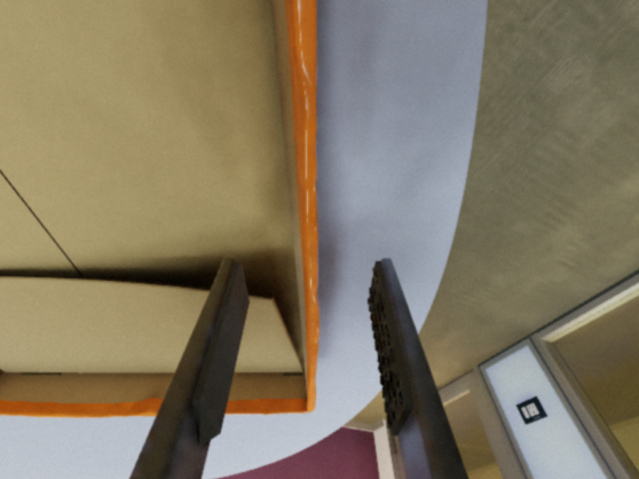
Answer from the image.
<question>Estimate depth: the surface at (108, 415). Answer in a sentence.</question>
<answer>The range from the camera to the surface at (108, 415) is 22.4 centimetres.</answer>
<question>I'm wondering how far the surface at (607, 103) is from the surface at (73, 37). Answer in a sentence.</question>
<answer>The real-world distance between the surface at (73, 37) and the surface at (607, 103) is approximately 117.4 centimetres.</answer>
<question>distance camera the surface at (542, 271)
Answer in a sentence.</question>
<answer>The surface at (542, 271) is at a depth of 126.1 centimetres.</answer>
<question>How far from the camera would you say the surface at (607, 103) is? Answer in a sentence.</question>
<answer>From where the picture was taken, the surface at (607, 103) is about 80.5 centimetres away.</answer>
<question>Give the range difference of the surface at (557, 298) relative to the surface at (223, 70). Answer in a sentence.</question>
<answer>The distance from the camera to the surface at (557, 298) exceeds that to the surface at (223, 70) by 129.0 centimetres.</answer>
